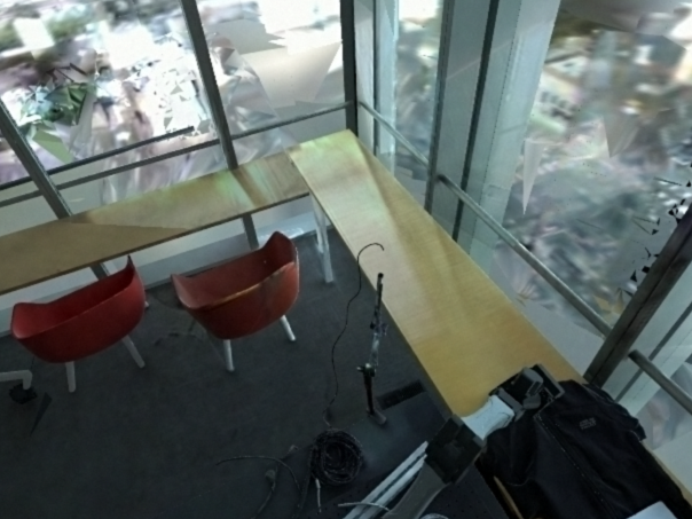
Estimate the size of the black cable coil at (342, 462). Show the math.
True size ≈ 15.6 cm
Opposite edges: (311, 447), (360, 471)
Apparent size = sqrt((360 - 311)^2 + (471 - 447)^2) = 55 px
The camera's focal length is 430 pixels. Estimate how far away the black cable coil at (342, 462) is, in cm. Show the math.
Distance = focal length * true size / apparent size = 430 * 15.6 / 55 = 122.0 cm
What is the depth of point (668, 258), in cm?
107.6
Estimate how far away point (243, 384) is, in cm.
233.6
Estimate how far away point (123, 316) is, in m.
2.021
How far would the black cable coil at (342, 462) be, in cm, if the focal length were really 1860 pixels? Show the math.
Distance = focal length * true size / apparent size = 1860 * 15.6 / 55 = 527.6 cm
